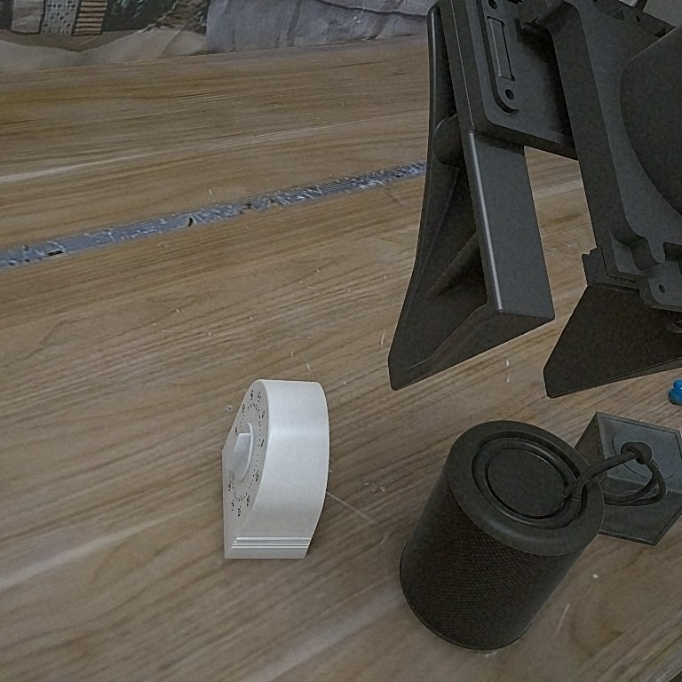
[request] Find the distance between the white arched block at x=256, y=511 and the camera.
[reply] ~16.1 in
[request] I wonder if the black speaker at x=518, y=553 is further away from the camera than the spot at pixel x=679, y=257. Return a boolean.
[reply] true
[request] How far are the white arched block at x=256, y=511 and the black speaker at x=518, y=553 from each other?
[reply] ~5.2 in
[request] How far away from the viewer does the spot at pixel x=184, y=267 sit?
[reply] ~24.1 in
[request] What's the depth of the spot at pixel x=6, y=632 in this frame?
[reply] ~15.3 in
[request] Estimate depth: the spot at pixel x=673, y=233.
[reply] ~8.4 in
[request] i need the depth for the spot at pixel x=195, y=313
[reply] ~22.8 in
[request] distance from the spot at pixel x=195, y=313 to the spot at pixel x=673, y=233?
[reply] ~16.3 in
